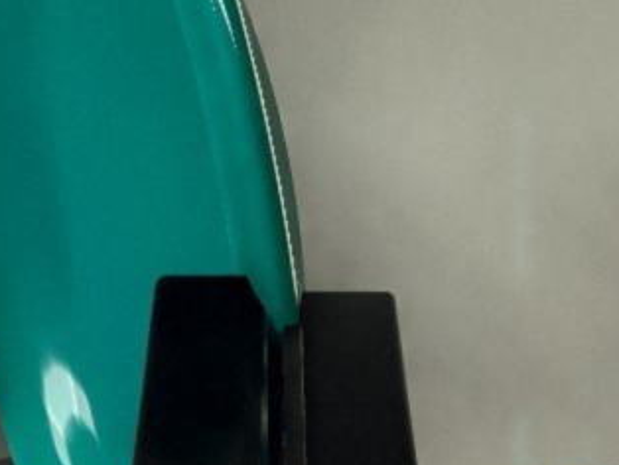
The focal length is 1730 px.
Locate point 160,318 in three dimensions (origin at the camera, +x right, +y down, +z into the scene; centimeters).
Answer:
(-0.9, 0.5, 10.1)

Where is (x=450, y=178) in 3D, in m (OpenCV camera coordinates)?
(0.026, -0.010, 0.319)

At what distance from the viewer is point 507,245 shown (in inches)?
12.35

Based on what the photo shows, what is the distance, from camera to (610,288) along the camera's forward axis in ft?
0.976

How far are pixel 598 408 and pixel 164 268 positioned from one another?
0.181 meters

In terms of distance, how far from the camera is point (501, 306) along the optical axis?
0.320 meters

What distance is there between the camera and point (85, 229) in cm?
16.4

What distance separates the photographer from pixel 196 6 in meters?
0.103

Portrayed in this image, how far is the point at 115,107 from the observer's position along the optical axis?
147mm

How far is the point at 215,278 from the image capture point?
10.5cm

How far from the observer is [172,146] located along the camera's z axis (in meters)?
0.134

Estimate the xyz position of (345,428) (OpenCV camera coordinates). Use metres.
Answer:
(0.002, 0.010, 0.093)

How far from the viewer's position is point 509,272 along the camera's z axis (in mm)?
316
